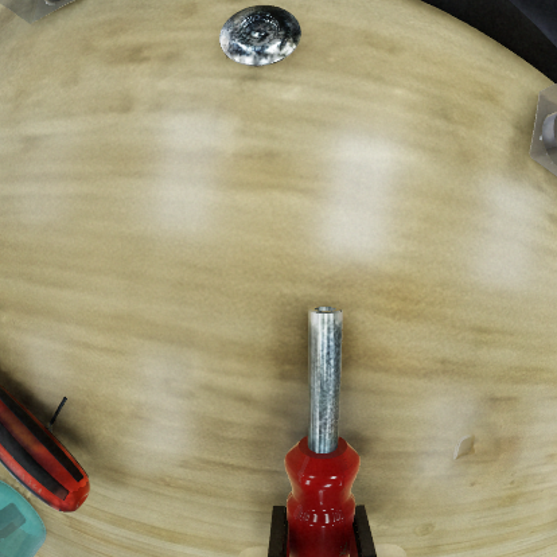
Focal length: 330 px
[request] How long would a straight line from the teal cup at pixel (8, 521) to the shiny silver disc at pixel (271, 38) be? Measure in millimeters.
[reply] Best guess: 294 mm.
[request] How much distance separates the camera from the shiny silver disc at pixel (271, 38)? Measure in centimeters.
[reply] The camera is 10.4 cm from the shiny silver disc at pixel (271, 38).
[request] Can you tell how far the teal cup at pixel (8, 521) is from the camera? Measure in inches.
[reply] The depth is 4.7 in.
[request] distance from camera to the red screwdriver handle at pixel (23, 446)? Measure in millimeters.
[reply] 101 mm.
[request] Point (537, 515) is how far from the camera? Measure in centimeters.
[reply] About 13.4 cm from the camera.
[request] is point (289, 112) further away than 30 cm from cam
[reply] No.
